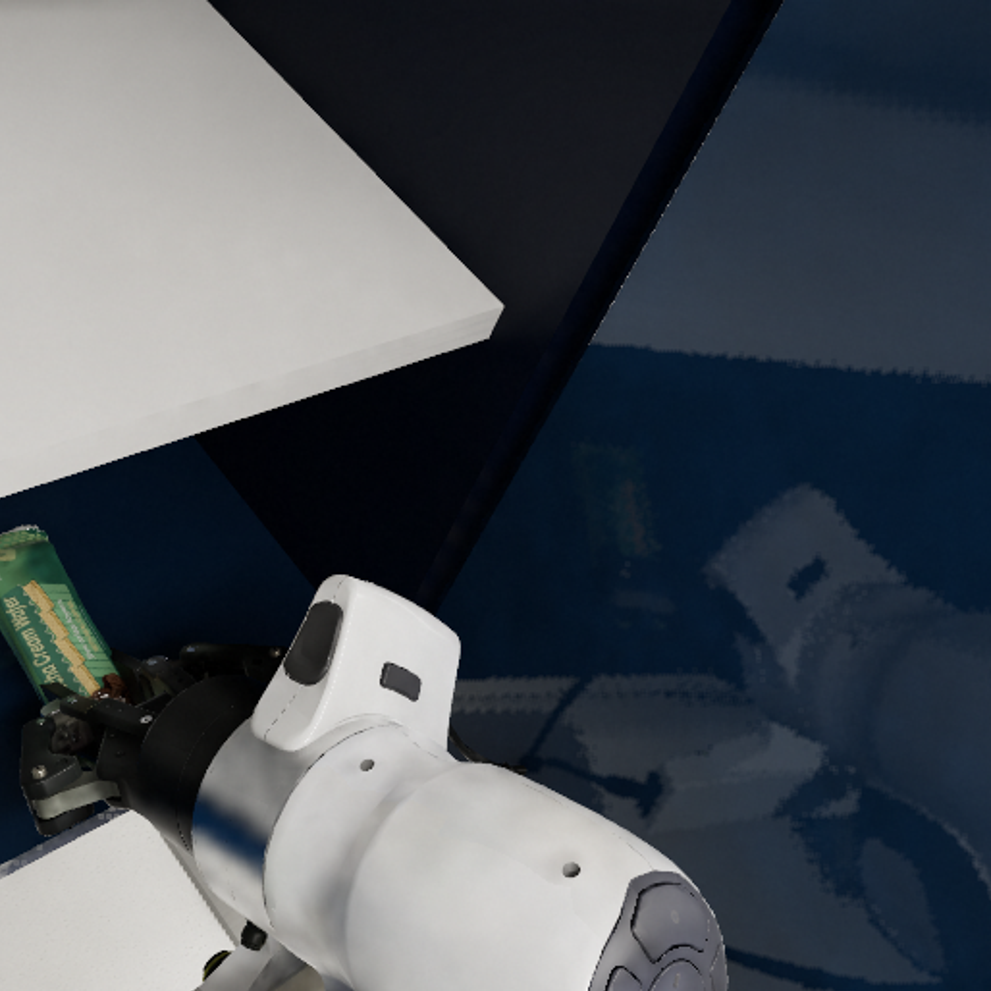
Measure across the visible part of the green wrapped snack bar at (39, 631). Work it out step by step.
True span ≈ 4.0 cm
Opposite edges: (11, 647), (84, 607)
Apparent span = √((84 − 11)² + (647 − 607)²) = 83 px
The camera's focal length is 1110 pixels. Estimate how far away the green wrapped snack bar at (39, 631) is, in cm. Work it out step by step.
Distance from the camera = focal length × true span ÷ apparent span = 1110 × 4.0 ÷ 83 = 53.5 cm
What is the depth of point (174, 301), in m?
0.415
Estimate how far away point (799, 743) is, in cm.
39.2
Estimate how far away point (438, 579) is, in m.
0.609
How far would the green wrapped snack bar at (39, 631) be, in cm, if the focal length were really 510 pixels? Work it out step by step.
Distance from the camera = focal length × true span ÷ apparent span = 510 × 4.0 ÷ 83 = 24.6 cm
